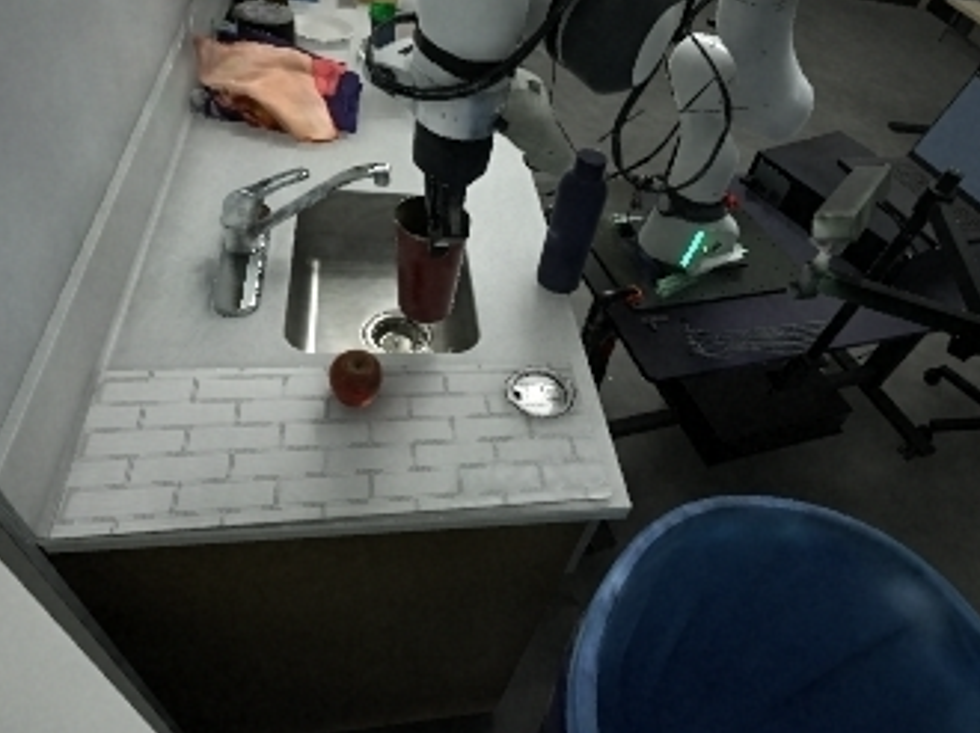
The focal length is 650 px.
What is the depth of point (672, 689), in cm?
117.2
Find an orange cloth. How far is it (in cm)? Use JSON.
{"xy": [295, 105], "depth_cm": 116.0}
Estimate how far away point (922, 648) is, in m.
0.840
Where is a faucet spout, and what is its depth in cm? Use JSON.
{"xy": [286, 212], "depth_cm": 90.5}
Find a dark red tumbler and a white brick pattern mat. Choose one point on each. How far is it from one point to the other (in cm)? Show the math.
Dark red tumbler: at (432, 283), depth ≈ 77.5 cm
White brick pattern mat: at (253, 437), depth ≈ 74.2 cm
Gap across the image ≈ 26.8 cm
Depth gap = 77.5 - 74.2 = 3.3 cm
Straight-line distance = sqrt(gap across the image^2 + depth gap^2) = sqrt(26.8^2 + 3.3^2) = 27.0 cm
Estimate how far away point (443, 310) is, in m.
0.825
